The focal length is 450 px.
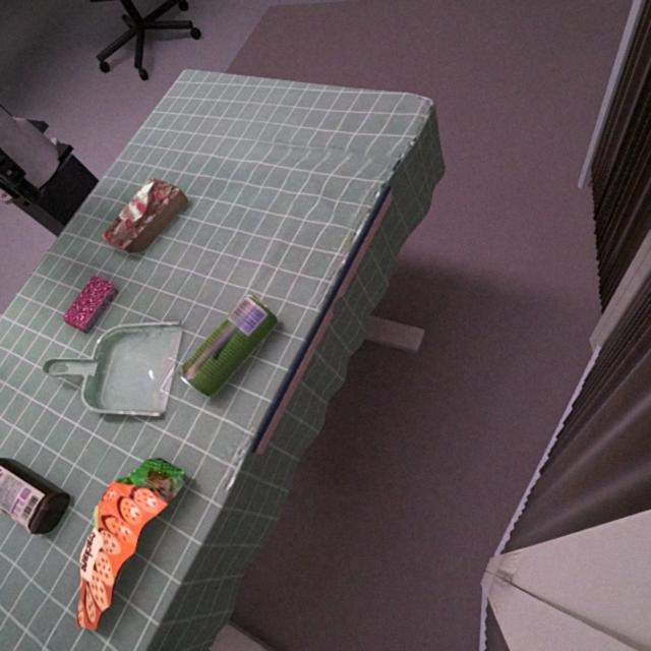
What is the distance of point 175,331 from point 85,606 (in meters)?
0.36

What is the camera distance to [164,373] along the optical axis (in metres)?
0.66

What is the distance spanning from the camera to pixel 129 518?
529mm

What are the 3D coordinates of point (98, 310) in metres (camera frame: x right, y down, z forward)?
(-0.377, -0.024, 0.749)

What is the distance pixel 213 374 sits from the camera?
1.924 ft

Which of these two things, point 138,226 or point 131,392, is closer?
point 131,392

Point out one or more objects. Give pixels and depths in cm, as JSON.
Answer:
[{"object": "light green dustpan", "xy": [122, 360], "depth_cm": 70.0}, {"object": "green drink can", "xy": [240, 338], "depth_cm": 59.4}, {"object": "dark brown bottle", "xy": [18, 494], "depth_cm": 59.7}, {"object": "brown patterned box", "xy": [167, 200], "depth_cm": 78.6}]

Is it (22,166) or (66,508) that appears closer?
(66,508)

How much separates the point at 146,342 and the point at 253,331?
0.686 feet

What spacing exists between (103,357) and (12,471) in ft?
0.62

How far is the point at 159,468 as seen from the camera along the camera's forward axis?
0.57m

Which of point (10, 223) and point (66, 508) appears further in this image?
point (10, 223)

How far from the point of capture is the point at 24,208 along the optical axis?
3.458ft

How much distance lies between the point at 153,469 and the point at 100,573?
0.12 metres

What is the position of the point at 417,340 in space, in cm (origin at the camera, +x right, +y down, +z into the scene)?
(26.5, 4.2, 129.9)

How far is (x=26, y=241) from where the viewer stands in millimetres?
2117

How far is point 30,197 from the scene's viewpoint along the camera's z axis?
637 millimetres

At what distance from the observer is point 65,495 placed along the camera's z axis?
1.989 ft
